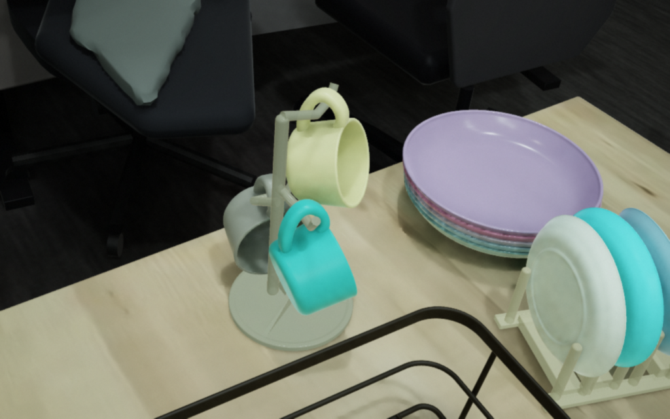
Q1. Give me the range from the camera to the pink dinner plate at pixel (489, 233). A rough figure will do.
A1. 61 cm

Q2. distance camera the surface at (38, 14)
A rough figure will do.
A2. 166 cm

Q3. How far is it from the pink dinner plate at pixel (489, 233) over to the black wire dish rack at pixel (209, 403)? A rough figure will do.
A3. 29 cm

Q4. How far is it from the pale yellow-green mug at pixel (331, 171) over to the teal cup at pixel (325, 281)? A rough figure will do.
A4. 7 cm

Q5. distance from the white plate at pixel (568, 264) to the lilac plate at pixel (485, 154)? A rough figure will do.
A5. 23 cm

